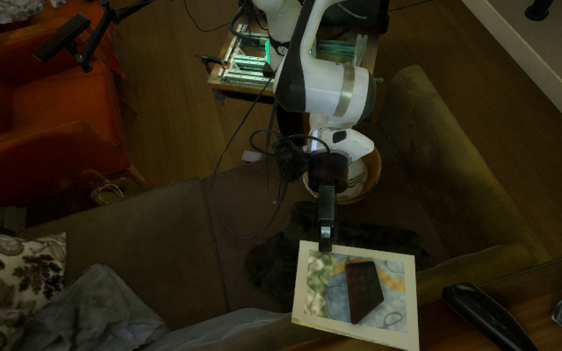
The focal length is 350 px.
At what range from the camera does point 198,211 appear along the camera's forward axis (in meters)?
1.407

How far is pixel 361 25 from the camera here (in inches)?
53.76

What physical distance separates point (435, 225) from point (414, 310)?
0.842 metres

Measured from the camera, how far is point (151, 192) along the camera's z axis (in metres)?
1.474

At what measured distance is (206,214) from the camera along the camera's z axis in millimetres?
1404

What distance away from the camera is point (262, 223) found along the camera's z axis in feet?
4.405

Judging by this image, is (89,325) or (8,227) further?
(8,227)

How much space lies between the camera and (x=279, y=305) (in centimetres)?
120.7

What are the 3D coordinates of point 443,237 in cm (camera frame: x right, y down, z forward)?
(57.8, 22.1, 124.4)

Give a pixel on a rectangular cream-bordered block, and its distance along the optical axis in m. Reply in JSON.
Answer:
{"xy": [327, 304], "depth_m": 0.537}

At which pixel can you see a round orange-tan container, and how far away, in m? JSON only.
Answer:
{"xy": [367, 159], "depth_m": 1.334}

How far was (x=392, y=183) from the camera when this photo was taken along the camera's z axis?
1.365m

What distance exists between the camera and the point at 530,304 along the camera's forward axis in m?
0.568

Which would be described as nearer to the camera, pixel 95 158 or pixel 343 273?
pixel 343 273

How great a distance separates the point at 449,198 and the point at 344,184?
68.6 cm

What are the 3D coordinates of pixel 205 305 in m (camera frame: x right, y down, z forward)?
(-0.265, 0.461, 1.233)

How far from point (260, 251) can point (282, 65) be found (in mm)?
815

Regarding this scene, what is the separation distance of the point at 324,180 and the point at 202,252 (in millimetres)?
850

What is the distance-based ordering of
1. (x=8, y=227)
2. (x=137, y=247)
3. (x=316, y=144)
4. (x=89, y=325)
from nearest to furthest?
(x=316, y=144) < (x=89, y=325) < (x=137, y=247) < (x=8, y=227)

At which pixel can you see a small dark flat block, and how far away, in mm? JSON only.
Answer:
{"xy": [371, 294], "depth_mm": 531}
